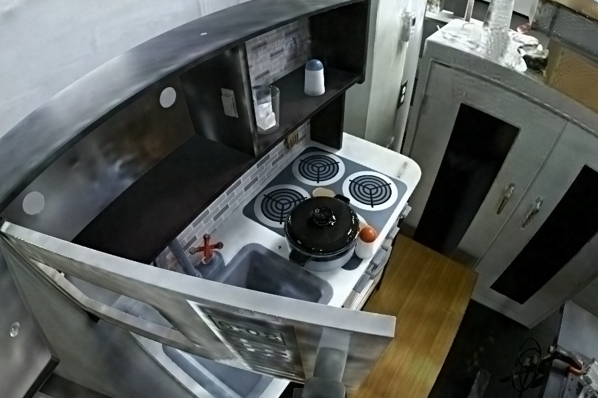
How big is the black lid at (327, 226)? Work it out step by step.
Real size ≈ 12.0 cm
Opposite edges: (285, 226), (359, 226)
Size in pixels = 359 - 285 = 74 px
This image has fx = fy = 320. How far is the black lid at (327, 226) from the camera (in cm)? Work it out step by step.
Distance = focal length × real size / size in pixels = 320 × 12.0 / 74 = 51.9 cm
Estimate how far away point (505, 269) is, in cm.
116.0
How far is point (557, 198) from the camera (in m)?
0.813
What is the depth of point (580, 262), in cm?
89.4
